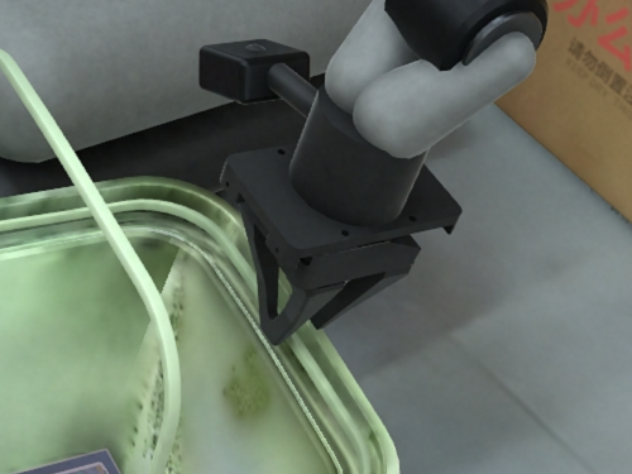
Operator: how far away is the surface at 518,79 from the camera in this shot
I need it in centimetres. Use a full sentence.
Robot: In camera coordinates, the surface at 518,79 has a depth of 67.0 cm.
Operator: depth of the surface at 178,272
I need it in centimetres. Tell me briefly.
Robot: The surface at 178,272 sits 84.3 cm from the camera.
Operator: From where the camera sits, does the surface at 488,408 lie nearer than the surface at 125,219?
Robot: no
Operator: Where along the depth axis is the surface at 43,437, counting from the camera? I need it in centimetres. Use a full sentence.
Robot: As far as I can tell, the surface at 43,437 is 89.7 cm from the camera.
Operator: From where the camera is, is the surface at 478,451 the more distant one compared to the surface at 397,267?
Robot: yes
